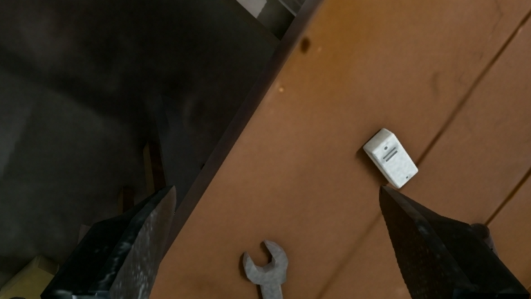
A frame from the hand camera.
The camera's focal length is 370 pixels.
the small rectangular box grasp width (cm) ... 2.3
the grey spanner z-depth (cm) ... 29.2
the small rectangular box distance from lens (cm) ... 26.9
